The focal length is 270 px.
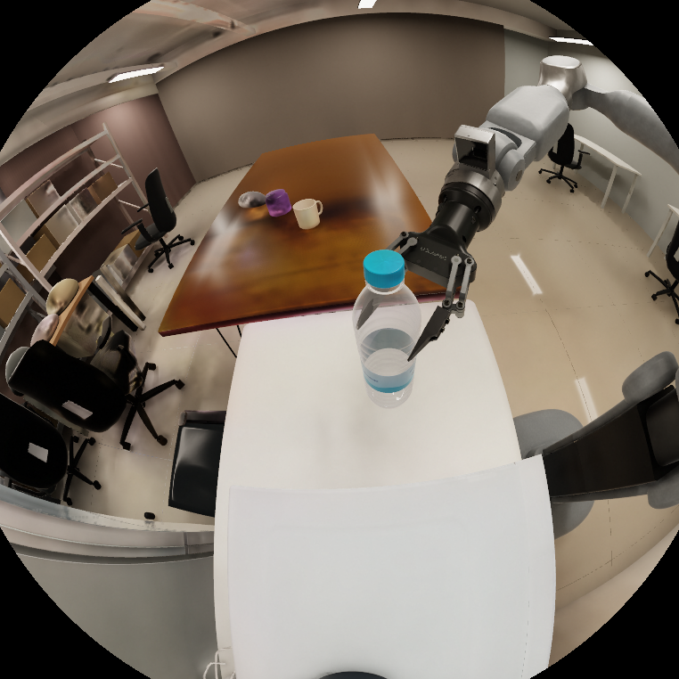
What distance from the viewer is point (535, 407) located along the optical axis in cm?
108.7

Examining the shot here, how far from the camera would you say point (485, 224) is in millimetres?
257

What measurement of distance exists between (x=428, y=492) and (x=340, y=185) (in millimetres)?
1324

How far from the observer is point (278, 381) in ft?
1.905

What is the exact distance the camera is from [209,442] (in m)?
0.723

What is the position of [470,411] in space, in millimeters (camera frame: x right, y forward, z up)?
(257, 472, -141)

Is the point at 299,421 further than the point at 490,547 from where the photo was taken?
Yes

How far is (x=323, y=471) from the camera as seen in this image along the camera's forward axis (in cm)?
45.6

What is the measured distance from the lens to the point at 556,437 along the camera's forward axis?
76.0cm

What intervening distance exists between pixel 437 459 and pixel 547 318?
1.524 metres

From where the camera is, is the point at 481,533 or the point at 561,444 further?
the point at 561,444

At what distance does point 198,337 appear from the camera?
5.678 ft

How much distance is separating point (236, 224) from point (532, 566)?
1.385 meters

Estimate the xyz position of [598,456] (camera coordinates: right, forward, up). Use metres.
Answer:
(0.602, 0.370, -0.273)

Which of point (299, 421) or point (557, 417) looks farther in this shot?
point (557, 417)

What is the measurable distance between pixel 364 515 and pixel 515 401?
1297 mm

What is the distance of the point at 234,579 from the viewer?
16.2 cm
